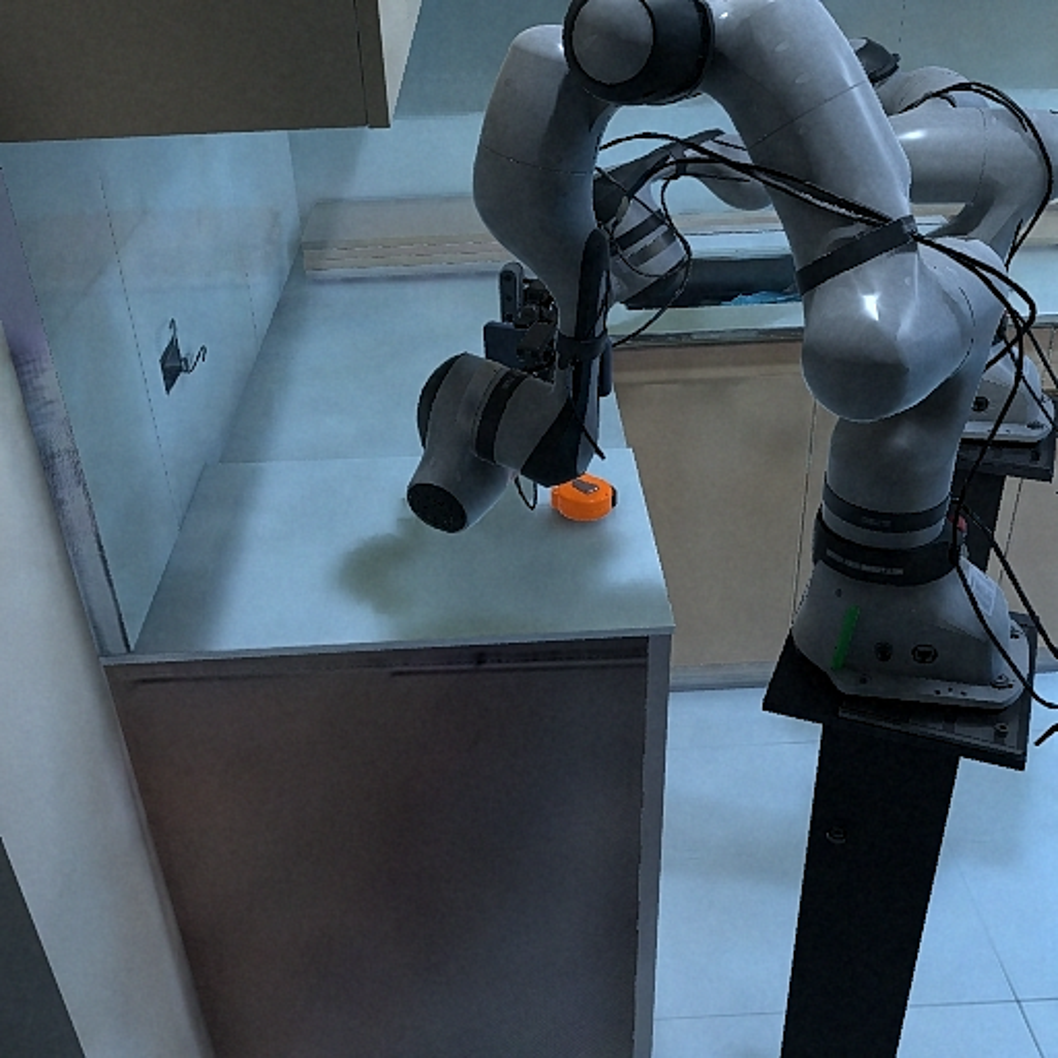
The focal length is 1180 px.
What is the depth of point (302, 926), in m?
1.485
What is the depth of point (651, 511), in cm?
222.0
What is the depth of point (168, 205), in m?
1.465
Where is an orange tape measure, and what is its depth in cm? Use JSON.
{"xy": [583, 505], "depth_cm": 141.5}
